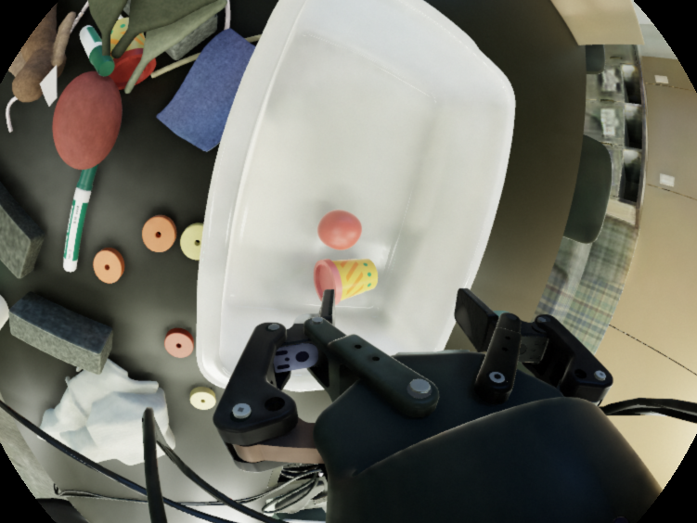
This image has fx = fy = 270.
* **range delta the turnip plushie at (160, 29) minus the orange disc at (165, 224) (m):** -0.094
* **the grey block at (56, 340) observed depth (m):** 0.140
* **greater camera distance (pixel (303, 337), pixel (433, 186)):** pixel (433, 186)
